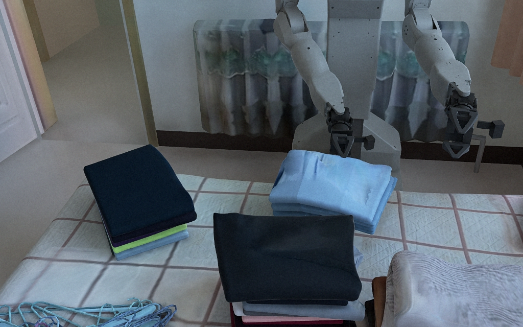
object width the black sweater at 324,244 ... 12 inches
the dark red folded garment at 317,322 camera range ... 41 inches
